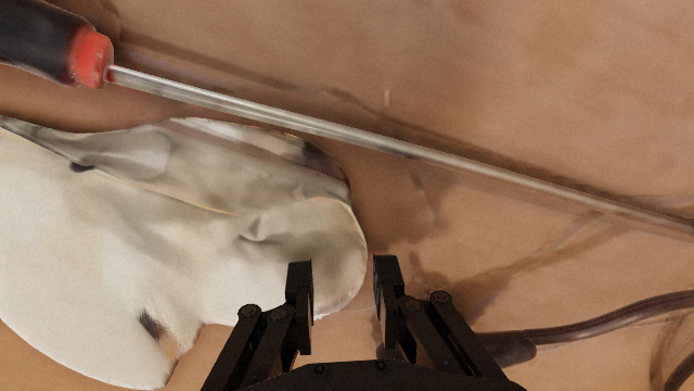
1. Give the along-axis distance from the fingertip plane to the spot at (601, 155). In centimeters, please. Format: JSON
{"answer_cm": 1.6}
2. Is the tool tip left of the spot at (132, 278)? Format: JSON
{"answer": false}
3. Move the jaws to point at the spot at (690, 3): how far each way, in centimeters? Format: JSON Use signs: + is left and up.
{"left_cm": -11.5, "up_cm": 9.3}
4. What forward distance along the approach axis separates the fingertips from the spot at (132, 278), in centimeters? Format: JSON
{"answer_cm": 0.7}
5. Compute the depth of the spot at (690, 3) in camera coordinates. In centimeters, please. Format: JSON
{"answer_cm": 15.1}
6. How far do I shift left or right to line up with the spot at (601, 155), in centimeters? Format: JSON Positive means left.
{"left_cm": -10.1}
